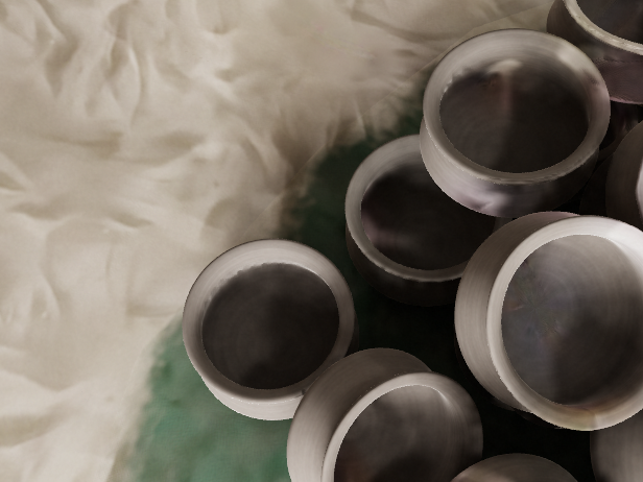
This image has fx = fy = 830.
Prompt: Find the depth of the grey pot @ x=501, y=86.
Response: around 0.895 m

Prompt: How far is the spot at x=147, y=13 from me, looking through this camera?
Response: around 1.152 m

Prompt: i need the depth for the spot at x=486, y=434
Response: around 0.878 m

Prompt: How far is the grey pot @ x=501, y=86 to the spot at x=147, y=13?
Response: around 0.528 m

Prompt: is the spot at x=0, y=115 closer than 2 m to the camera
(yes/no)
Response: yes

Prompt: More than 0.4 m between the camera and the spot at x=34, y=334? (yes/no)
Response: yes

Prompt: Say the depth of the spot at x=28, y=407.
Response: around 0.931 m

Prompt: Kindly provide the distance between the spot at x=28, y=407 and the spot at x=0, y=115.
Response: around 0.408 m

